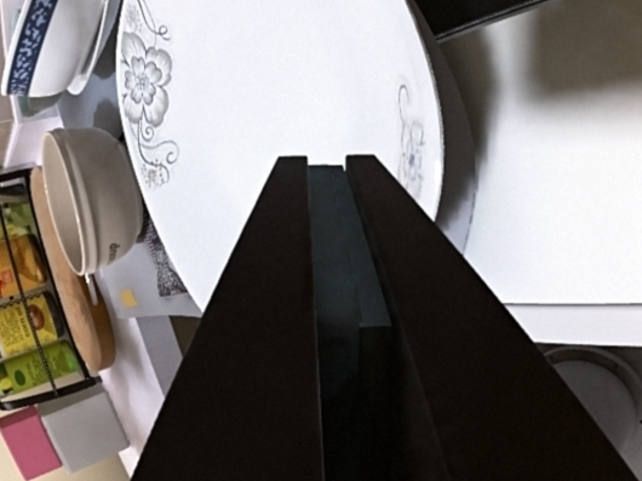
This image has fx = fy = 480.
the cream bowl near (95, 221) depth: 31.9 centimeters.
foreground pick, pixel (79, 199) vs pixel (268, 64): Pixel (268, 64).
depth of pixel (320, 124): 17.7 centimeters.
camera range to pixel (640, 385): 47.2 centimeters.
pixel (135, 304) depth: 46.5 centimeters.
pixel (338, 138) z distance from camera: 17.2 centimeters.
